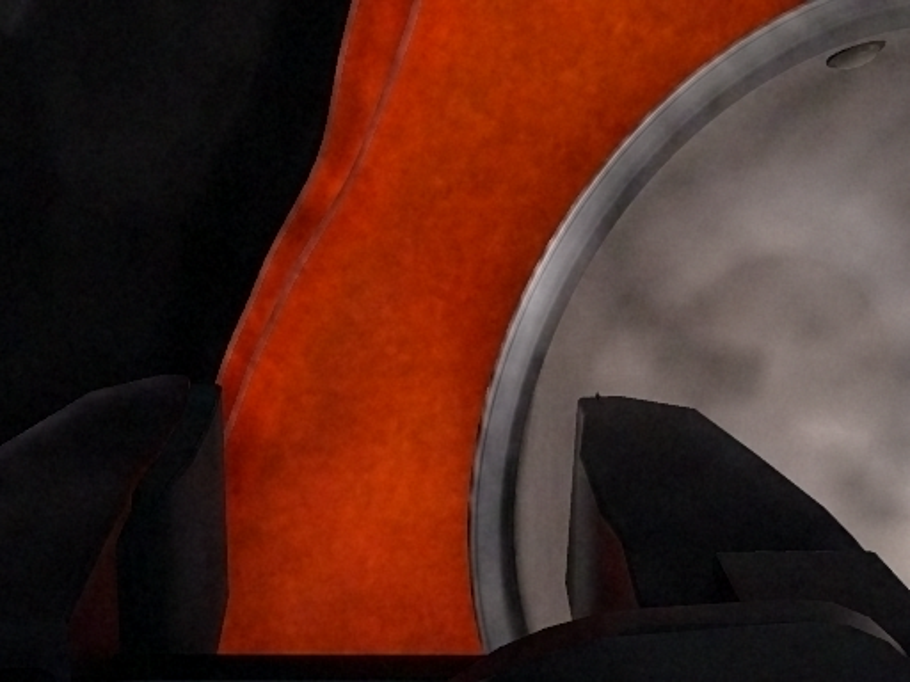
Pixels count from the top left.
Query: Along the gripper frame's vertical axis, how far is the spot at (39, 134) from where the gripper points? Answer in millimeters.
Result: 35mm up
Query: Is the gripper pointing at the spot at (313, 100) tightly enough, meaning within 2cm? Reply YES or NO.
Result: NO
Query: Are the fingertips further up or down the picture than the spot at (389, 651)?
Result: up
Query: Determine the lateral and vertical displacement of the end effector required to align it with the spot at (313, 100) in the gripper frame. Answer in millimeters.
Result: 11mm to the left, 39mm up
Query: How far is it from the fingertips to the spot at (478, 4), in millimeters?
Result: 51mm
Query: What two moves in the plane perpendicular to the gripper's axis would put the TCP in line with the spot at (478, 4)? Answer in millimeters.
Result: 8mm to the right, 49mm up
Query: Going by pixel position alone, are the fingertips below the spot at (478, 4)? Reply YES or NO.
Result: YES
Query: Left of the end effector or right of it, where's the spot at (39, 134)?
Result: left
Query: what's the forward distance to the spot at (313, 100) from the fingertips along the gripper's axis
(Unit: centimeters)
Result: 2cm
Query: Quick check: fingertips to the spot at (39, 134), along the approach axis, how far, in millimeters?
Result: 13mm
